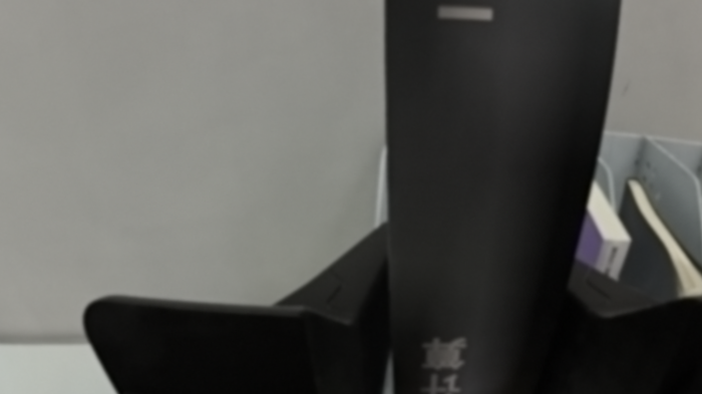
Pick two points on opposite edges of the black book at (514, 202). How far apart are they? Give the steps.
Actual size: about 2.4 cm
Endpoints: (387, 202), (589, 202)
Size in the image = 589 - 387 = 202 px
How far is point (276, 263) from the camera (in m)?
0.463
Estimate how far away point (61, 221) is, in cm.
37.9
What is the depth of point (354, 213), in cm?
45.1
